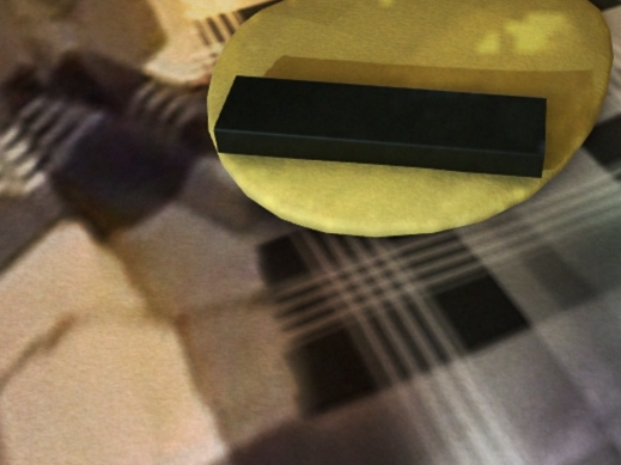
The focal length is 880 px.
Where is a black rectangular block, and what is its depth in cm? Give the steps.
Pixel: (385, 135)
Edge pixels: (219, 113), (545, 138)
Apparent size = √((545 - 219)² + (138 - 113)²) = 327 px
Real size ≈ 16.8 cm
Depth = focal length · real size / apparent size = 880 · 16.8 / 327 = 45.2 cm
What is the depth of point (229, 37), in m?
0.56
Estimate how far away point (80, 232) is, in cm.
43.5
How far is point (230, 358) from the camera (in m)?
0.37
